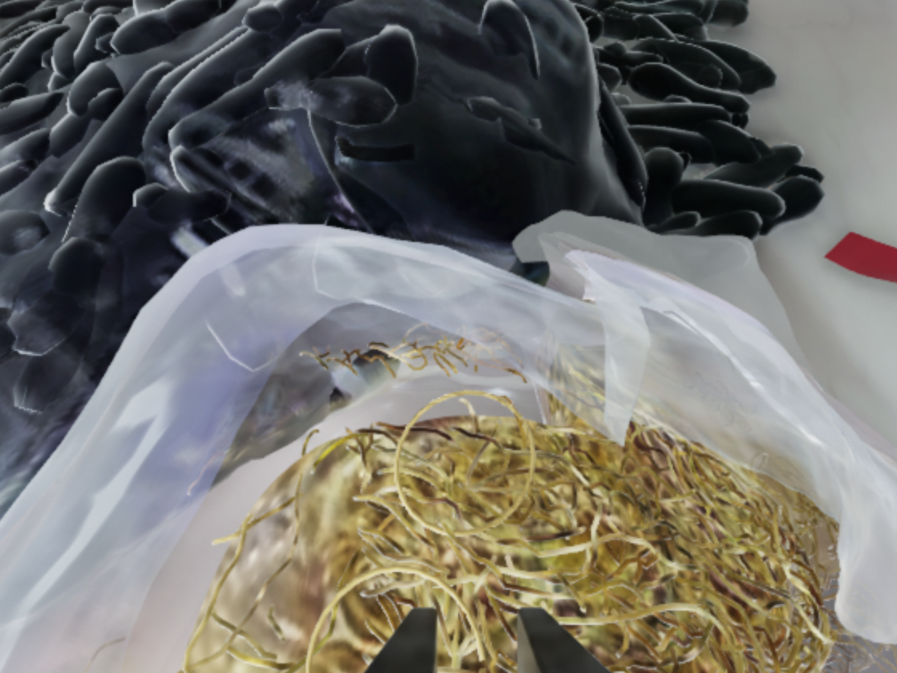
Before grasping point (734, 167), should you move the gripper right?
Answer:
Yep
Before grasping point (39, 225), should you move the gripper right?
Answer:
Nope
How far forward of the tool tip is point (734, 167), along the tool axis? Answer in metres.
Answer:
Only counting the approach direction, point (734, 167) is forward of the fingertip plane by 0.131 m.
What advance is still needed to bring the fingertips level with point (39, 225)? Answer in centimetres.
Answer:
Measured along the approach axis, the fingertips are short of point (39, 225) by 5.4 cm.
